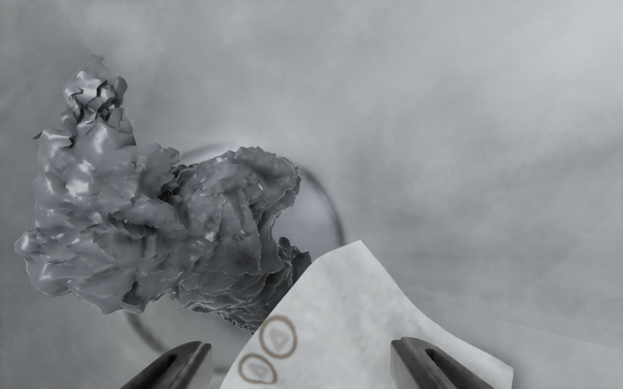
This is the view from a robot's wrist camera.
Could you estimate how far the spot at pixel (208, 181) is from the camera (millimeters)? 116 mm.
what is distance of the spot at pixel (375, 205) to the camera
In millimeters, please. 234 mm.
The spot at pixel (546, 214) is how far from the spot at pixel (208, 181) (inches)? 4.7 in.
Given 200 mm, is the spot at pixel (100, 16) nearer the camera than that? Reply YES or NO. YES.
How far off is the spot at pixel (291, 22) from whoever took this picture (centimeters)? 14.9 cm.
